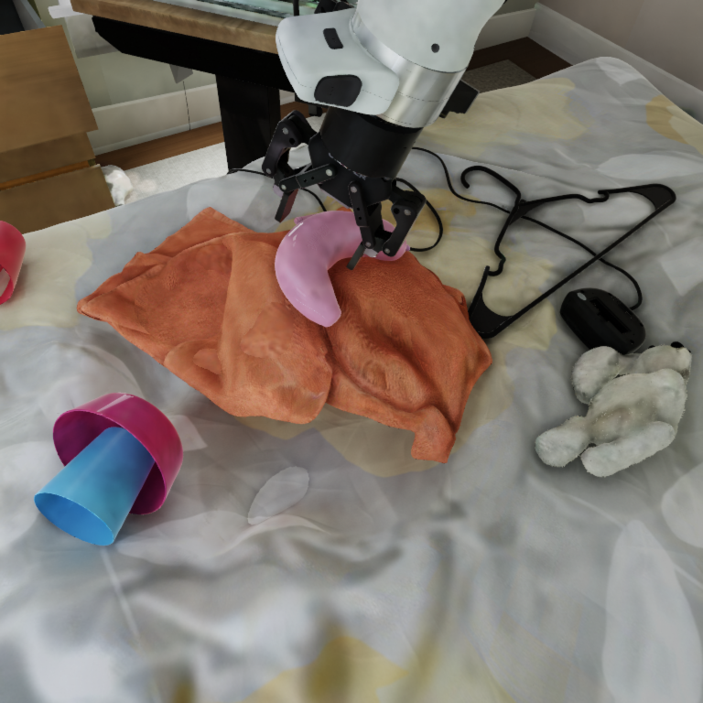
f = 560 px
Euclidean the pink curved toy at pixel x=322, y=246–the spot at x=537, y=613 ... 15 inches.
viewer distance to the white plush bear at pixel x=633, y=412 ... 22 inches.
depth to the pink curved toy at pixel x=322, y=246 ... 21 inches.
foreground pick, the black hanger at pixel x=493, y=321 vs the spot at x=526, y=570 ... The spot at x=526, y=570.
